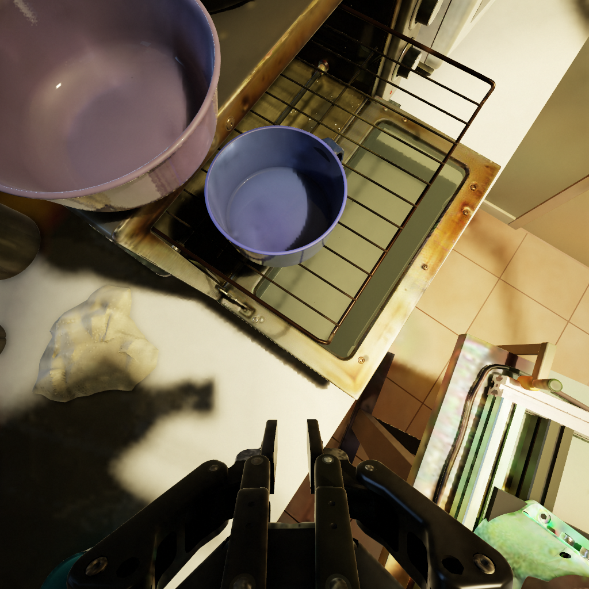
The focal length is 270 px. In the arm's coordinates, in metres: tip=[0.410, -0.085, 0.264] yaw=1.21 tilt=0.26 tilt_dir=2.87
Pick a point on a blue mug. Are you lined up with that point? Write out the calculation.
Blue mug: pixel (259, 200)
Going straight down, the gripper lands at: (297, 389)
Gap right in the picture: about -0.032 m
Gap up in the picture: about 0.188 m
Picture right, in the arm's axes = (cos(yaw), sin(yaw)) = (cos(1.21), sin(1.21)) = (0.353, 0.936)
Picture up, in the arm's axes = (-sin(yaw), cos(yaw)) = (-0.936, 0.353)
Move = gap right * picture right + gap up * picture up = -0.032 * (0.353, 0.936) + 0.188 * (-0.936, 0.353) = (-0.187, 0.036) m
New position = tip + move = (0.410, -0.085) + (-0.187, 0.036) = (0.223, -0.049) m
Distance to move = sqrt((-0.187)^2 + 0.036^2) = 0.190 m
Lined up (within 0.02 m)? 0.190 >= 0.02, so no
